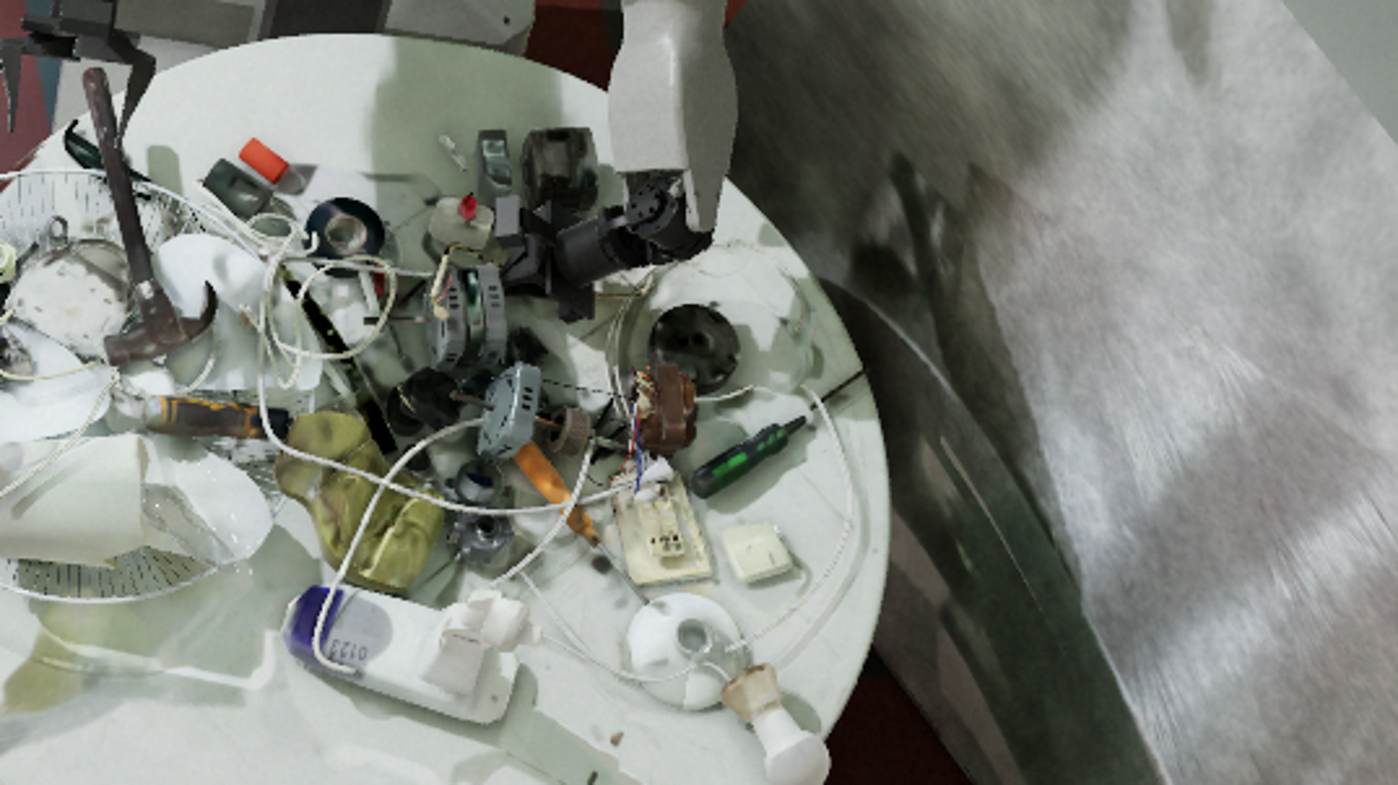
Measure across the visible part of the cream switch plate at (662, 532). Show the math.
Real size ≈ 7.6 cm
Edge pixels: (621, 546), (696, 522)
Apparent size = √((696 − 621)² + (546 − 522)²) = 79 px
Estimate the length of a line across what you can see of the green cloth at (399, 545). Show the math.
Real size ≈ 6.6 cm
Edge pixels: (364, 529), (428, 558)
Apparent size = √((428 − 364)² + (558 − 529)²) = 70 px
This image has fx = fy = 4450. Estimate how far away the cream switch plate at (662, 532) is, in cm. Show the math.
Distance from the camera = focal length × real size / apparent size = 4450 × 7.6 / 79 = 428.1 cm
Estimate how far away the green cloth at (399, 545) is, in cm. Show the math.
Distance from the camera = focal length × real size / apparent size = 4450 × 6.6 / 70 = 419.6 cm
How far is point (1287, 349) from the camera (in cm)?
406.8
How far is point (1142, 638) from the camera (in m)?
4.472
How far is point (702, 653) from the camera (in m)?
4.142
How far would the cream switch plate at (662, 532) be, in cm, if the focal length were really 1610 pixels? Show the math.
Distance from the camera = focal length × real size / apparent size = 1610 × 7.6 / 79 = 154.9 cm
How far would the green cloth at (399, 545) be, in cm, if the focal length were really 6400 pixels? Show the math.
Distance from the camera = focal length × real size / apparent size = 6400 × 6.6 / 70 = 603.4 cm
